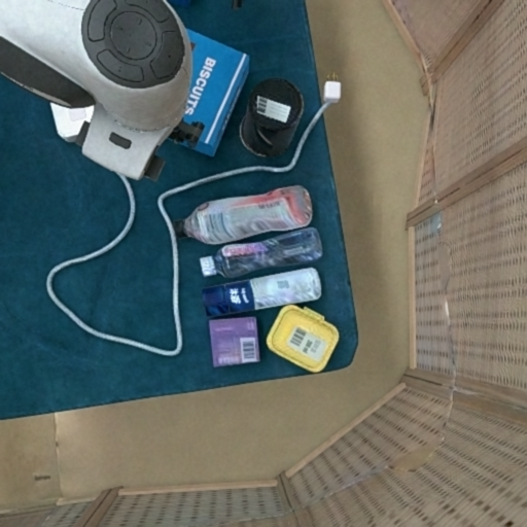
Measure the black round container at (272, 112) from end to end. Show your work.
Actual span ≈ 12.9 cm
Edges: (259, 155), (284, 79)
Span in the image = √((284 − 259)² + (155 − 79)²) = 80 px
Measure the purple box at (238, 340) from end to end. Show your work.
Actual span ≈ 7.0 cm
Edges: (211, 343), (258, 339)
Span in the image = √((258 − 211)² + (343 − 339)²) = 47 px
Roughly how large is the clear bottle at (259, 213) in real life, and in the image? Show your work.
Actual span ≈ 19.1 cm
Edges: (186, 228), (310, 203)
Span in the image = √((310 − 186)² + (228 − 203)²) = 126 px
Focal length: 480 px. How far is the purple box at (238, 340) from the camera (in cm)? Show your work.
Depth = focal length × actual span / span in the image = 480 × 7.0 / 47 = 71.5 cm
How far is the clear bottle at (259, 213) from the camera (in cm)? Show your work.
Depth = focal length × actual span / span in the image = 480 × 19.1 / 126 = 72.8 cm
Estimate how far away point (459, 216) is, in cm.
119.9
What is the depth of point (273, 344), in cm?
69.1
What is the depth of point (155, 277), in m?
0.754
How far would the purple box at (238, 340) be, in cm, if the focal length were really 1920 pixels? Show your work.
Depth = focal length × actual span / span in the image = 1920 × 7.0 / 47 = 286.0 cm
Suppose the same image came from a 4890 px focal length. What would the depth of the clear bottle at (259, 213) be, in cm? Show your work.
Depth = focal length × actual span / span in the image = 4890 × 19.1 / 126 = 741.3 cm
